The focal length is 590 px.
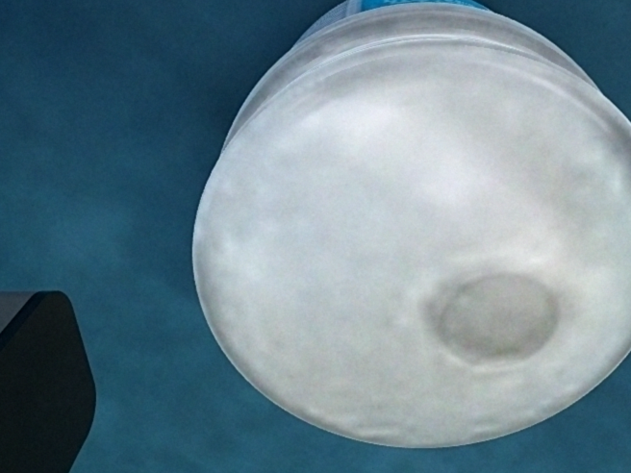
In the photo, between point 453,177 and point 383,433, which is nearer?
point 453,177

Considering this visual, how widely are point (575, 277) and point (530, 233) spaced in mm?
10

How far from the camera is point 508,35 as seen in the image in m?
0.083

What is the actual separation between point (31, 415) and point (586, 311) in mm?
72

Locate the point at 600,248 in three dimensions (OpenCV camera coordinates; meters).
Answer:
(0.039, 0.002, 0.077)

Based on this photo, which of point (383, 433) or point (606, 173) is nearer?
point (606, 173)

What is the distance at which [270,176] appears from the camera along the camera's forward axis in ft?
0.253

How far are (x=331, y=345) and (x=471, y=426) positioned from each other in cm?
2.9

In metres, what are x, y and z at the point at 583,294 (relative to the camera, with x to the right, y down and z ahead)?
(0.038, 0.008, 0.081)

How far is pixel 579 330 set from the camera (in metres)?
0.084

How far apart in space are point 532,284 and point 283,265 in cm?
3.5

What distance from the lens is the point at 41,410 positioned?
0.225ft

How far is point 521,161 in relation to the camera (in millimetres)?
72

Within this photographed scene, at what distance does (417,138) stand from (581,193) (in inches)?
0.90

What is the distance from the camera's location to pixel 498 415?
95mm

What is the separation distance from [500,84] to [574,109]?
0.033 ft

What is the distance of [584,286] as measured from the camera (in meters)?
0.080

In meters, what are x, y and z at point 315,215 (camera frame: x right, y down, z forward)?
(0.000, -0.003, 0.078)

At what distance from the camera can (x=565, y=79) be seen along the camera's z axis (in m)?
0.070

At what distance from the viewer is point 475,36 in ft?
0.268

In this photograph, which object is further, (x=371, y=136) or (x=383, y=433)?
(x=383, y=433)
